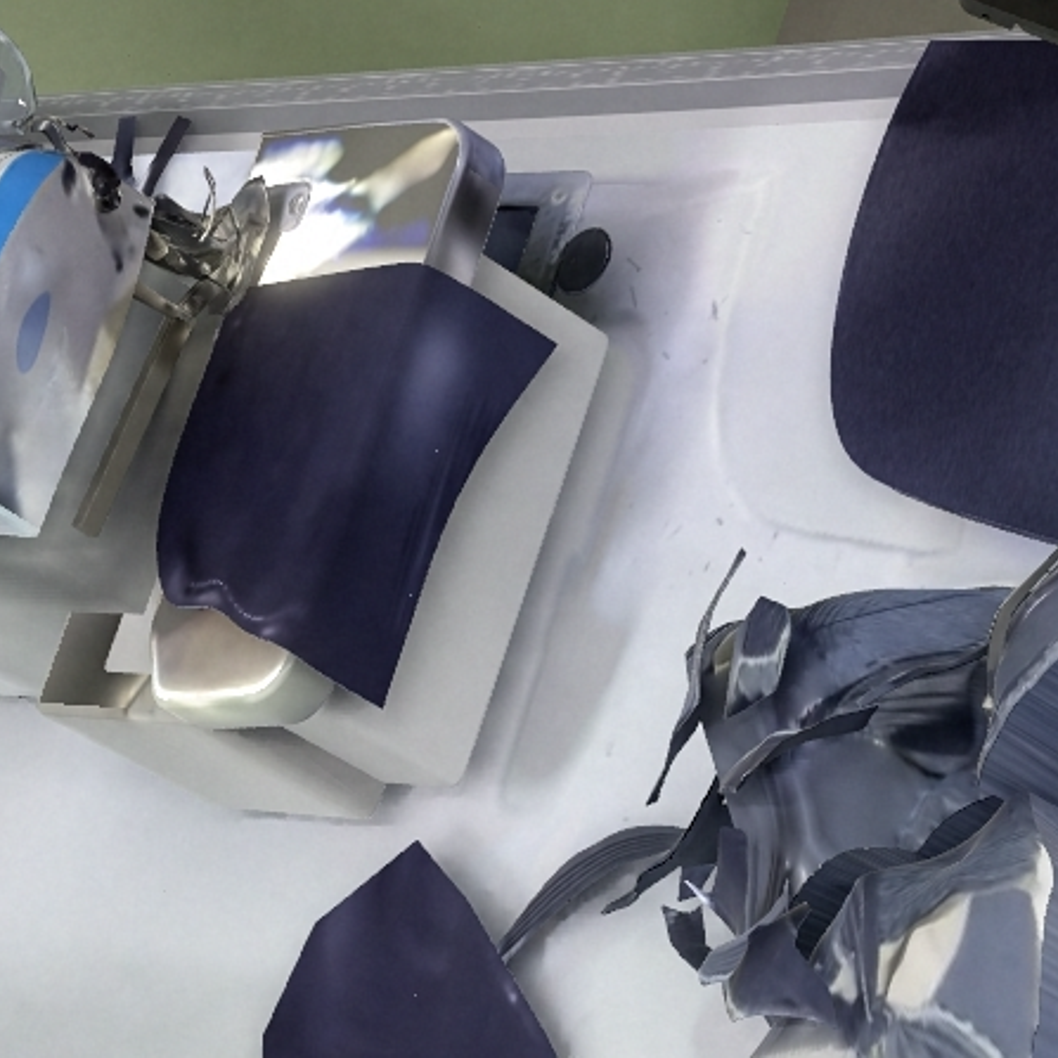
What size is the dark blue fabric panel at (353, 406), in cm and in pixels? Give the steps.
Physical span: about 13.8 cm
Edges: (246, 631), (423, 263)
Apparent span = sqrt((423 - 246)^2 + (631 - 263)^2) = 408 px
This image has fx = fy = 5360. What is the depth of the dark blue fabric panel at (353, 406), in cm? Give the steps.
Distance from the camera = focal length * physical span / apparent span = 5360 * 13.8 / 408 = 181.3 cm
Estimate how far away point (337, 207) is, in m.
1.842
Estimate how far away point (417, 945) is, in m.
1.798
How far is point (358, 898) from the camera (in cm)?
183.3
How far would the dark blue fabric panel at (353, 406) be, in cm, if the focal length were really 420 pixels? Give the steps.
Distance from the camera = focal length * physical span / apparent span = 420 * 13.8 / 408 = 14.2 cm
